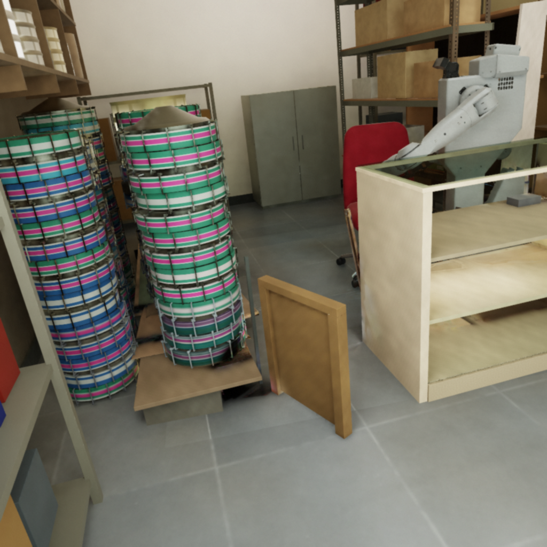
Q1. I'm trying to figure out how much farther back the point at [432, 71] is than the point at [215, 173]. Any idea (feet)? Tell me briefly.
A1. Depth difference is 3.9 ft.

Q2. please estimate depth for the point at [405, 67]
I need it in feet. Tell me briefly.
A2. It's roughly 10.5 ft from the lens.

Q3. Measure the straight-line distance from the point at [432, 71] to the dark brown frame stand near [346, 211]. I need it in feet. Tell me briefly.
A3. They're about 4.3 ft apart.

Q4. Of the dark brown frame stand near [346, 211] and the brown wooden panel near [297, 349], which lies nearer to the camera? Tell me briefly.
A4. Looks like the brown wooden panel.

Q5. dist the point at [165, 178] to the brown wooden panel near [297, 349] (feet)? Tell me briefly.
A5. My estimate is 2.6 ft.

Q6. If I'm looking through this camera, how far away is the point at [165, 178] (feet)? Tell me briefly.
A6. About 5.5 ft.

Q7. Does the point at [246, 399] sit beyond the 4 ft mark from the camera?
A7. Yes.

